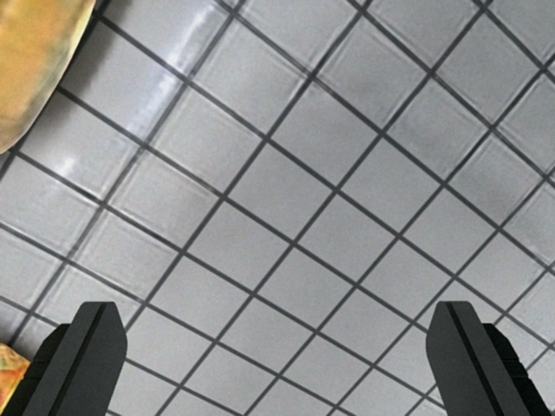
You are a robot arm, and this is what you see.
Does the camera see the spot at pixel (x=135, y=286) at a greater distance than the spot at pixel (x=121, y=99)?

yep

The spot at pixel (x=341, y=256) vs the spot at pixel (x=182, y=134): is the first one nearer the camera?

nope

I'd like to know the distance between the spot at pixel (x=16, y=92) and the spot at pixel (x=341, y=256). Tell me briefly.

Around 6.7 inches, point to point.

the depth at the spot at pixel (x=16, y=92)? Tell me briefly.

5.5 inches or so.

In terms of distance to the camera, which is greater: the spot at pixel (x=211, y=378) or the spot at pixel (x=258, y=156)? Tell me briefly.

My answer is the spot at pixel (x=211, y=378).

